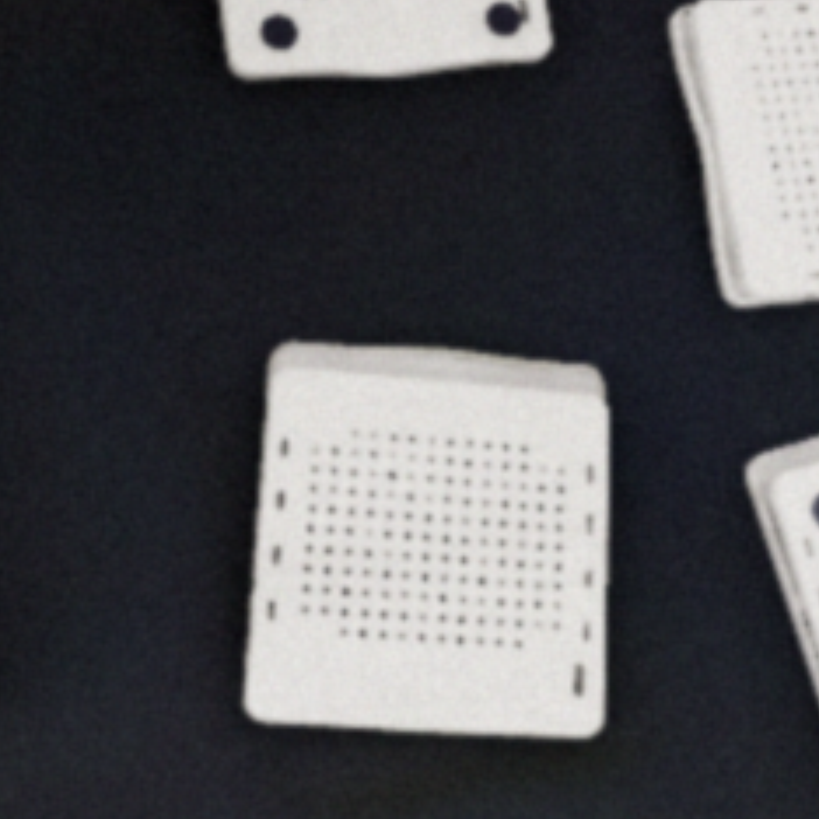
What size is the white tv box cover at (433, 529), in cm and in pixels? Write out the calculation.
Real size: about 10.1 cm
Endpoints: (421, 731), (443, 381)
Apparent size = sqrt((443 - 421)^2 + (731 - 381)^2) = 351 px
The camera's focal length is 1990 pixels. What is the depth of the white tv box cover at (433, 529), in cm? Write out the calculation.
Depth = focal length * real size / apparent size = 1990 * 10.1 / 351 = 57.3 cm
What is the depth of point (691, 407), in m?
0.632
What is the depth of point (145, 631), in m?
0.560
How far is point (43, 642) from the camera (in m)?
0.551
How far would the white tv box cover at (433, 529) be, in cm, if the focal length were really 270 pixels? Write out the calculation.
Depth = focal length * real size / apparent size = 270 * 10.1 / 351 = 7.8 cm
